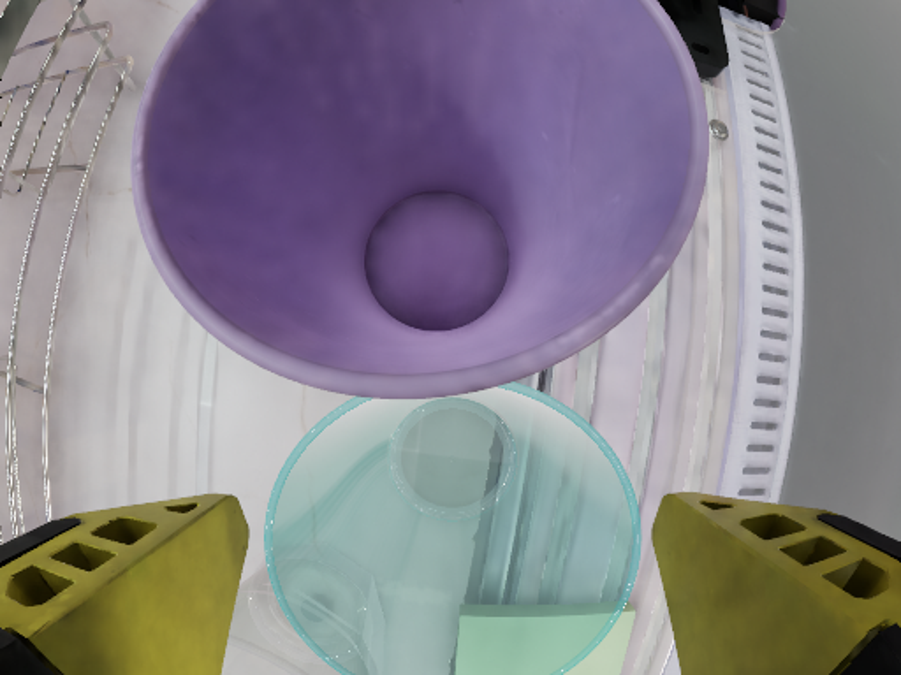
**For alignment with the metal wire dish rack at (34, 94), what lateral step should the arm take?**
15.8 cm to the left

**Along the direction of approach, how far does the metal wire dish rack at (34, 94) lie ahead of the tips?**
5.7 cm

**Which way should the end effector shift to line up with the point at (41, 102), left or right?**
left

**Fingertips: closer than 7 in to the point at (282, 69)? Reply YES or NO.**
YES

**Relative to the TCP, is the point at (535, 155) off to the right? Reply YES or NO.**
YES

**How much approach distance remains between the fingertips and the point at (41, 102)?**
16.5 cm

